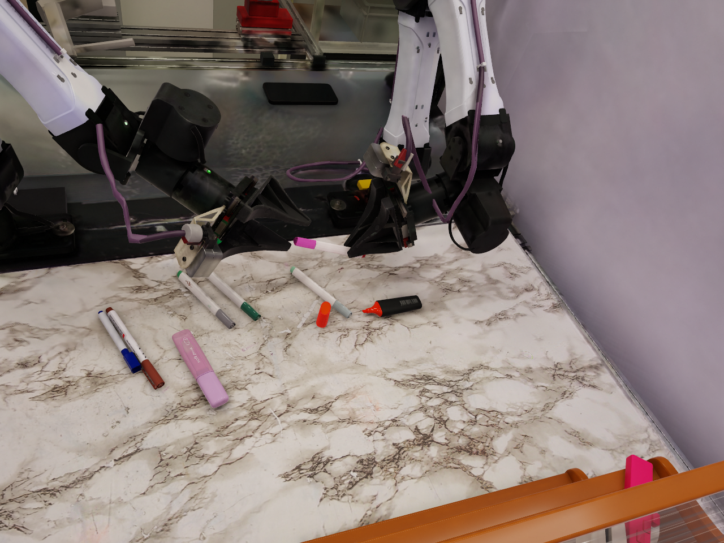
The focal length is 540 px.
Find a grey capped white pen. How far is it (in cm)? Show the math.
Location: (321, 294)
Endpoints: (290, 268), (334, 303)
Apparent size = sqrt((334 - 290)^2 + (303 - 268)^2) = 56 px
Real size: about 9.2 cm
Depth = focal length * real size / apparent size = 540 * 9.2 / 56 = 88.7 cm
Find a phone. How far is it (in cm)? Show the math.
Location: (309, 92)
Endpoints: (264, 93), (335, 94)
Apparent size = sqrt((335 - 264)^2 + (94 - 93)^2) = 71 px
Real size: about 16.2 cm
Depth = focal length * real size / apparent size = 540 * 16.2 / 71 = 123.2 cm
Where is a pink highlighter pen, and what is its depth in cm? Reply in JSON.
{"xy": [192, 355], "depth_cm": 70.0}
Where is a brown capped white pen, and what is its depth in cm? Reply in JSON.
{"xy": [120, 327], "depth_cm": 71.2}
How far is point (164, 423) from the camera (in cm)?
65.1
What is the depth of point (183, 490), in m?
0.605
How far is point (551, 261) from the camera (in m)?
1.023
